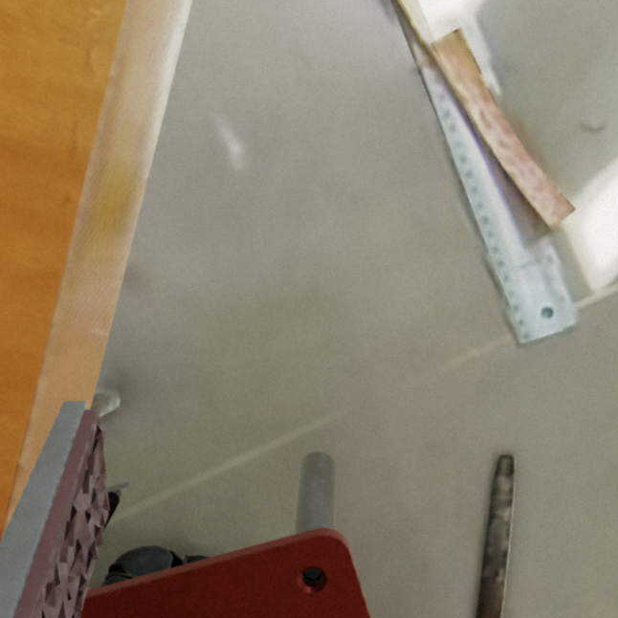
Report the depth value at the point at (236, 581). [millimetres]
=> Roughly 526 millimetres from the viewpoint.
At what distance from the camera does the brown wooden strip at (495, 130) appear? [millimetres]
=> Depth: 743 millimetres.
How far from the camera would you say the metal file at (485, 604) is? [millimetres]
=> Roughly 814 millimetres.
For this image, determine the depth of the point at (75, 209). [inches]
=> Roughly 11 inches.
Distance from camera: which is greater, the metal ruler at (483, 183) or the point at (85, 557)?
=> The metal ruler at (483, 183), I'd say.
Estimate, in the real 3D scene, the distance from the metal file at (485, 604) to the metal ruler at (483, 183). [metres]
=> Estimated: 0.28 metres.
